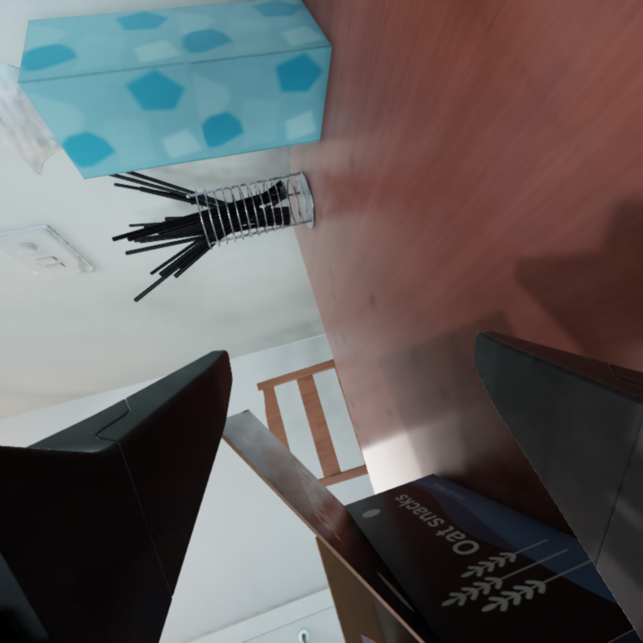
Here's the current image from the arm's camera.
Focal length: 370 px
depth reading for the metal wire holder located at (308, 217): 57 centimeters.
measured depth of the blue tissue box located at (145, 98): 32 centimeters.
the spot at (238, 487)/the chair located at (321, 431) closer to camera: The chair located at (321, 431).
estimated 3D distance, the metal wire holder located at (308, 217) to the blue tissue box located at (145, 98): 29 centimeters.
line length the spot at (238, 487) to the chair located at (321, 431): 68 centimeters.
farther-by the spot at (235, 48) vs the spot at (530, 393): 24 centimeters.
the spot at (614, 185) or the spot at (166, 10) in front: The spot at (614, 185).
